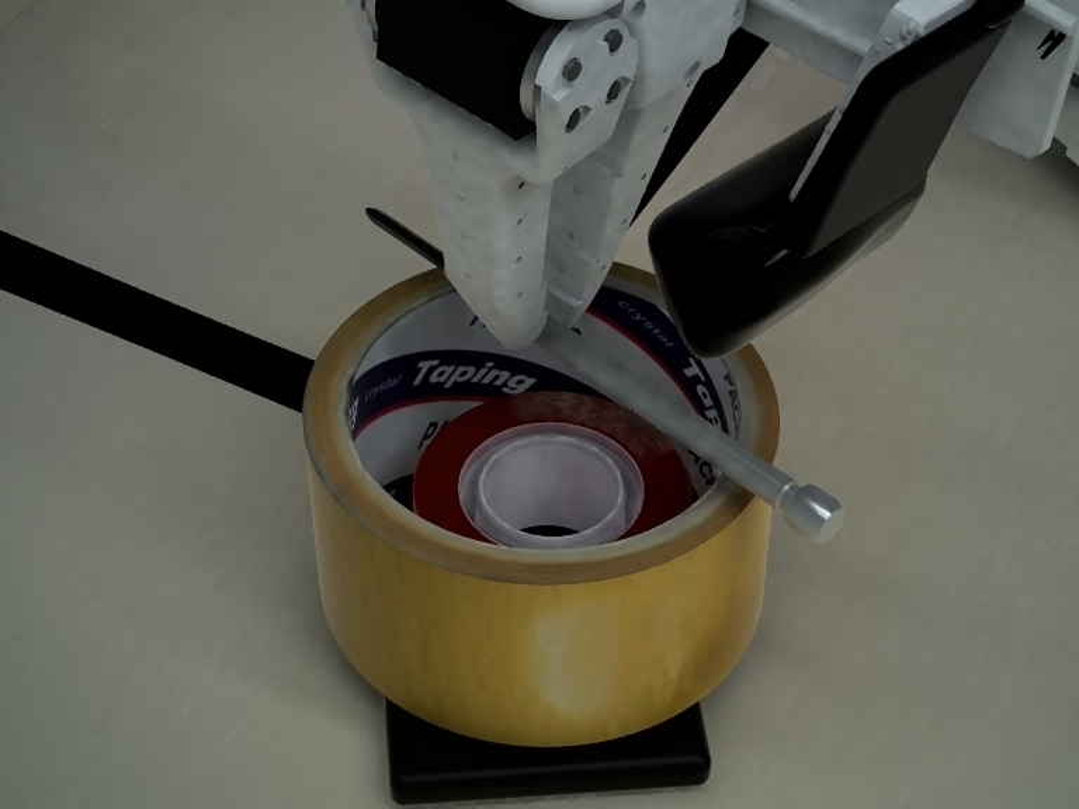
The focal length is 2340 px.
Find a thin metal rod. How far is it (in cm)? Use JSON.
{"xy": [704, 440], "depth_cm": 42.5}
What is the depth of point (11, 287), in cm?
55.4
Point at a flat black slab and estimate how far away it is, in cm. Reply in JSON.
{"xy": [683, 740], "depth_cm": 45.1}
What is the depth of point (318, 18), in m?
0.636
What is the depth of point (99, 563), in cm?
49.2
